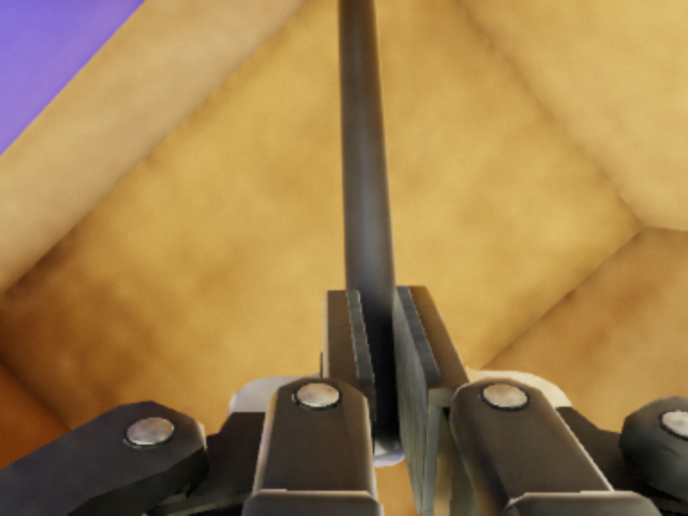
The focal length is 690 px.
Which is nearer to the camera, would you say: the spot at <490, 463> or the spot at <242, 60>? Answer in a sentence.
The spot at <490, 463> is closer.
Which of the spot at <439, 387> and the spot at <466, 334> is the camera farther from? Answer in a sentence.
The spot at <466, 334> sits farther back.
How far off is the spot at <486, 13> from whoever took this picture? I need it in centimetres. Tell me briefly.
25 centimeters, roughly.
